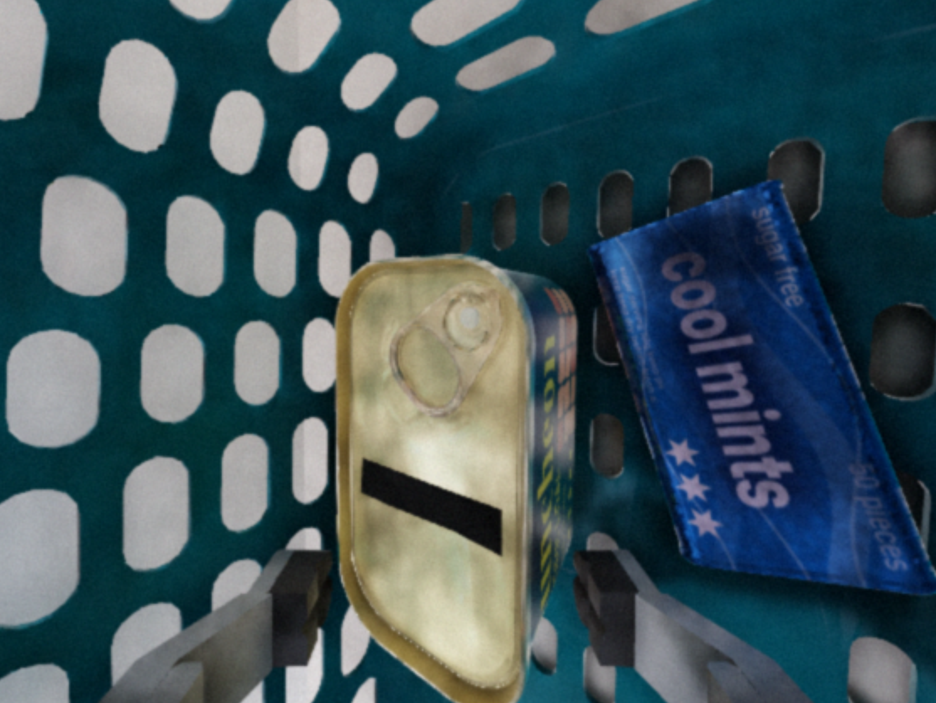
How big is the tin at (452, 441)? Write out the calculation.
Actual size ~ 10.2 cm
Endpoints: (447, 697), (457, 254)
Apparent size = sqrt((457 - 447)**2 + (697 - 254)**2) = 443 px
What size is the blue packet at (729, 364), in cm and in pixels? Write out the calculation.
Actual size ~ 7.9 cm
Endpoints: (670, 215), (817, 581)
Apparent size = sqrt((817 - 670)**2 + (581 - 215)**2) = 394 px
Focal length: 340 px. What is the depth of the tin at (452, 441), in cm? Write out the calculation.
Distance = focal length * actual size / apparent size = 340 * 10.2 / 443 = 7.8 cm
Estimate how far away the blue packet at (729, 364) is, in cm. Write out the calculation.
Distance = focal length * actual size / apparent size = 340 * 7.9 / 394 = 6.8 cm
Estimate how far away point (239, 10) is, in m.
0.069
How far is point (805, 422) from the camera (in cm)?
6.7
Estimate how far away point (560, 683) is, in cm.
11.5
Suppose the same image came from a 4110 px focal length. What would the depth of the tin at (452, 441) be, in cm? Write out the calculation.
Distance = focal length * actual size / apparent size = 4110 * 10.2 / 443 = 94.6 cm
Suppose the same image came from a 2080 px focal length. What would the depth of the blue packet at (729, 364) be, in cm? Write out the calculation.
Distance = focal length * actual size / apparent size = 2080 * 7.9 / 394 = 41.7 cm
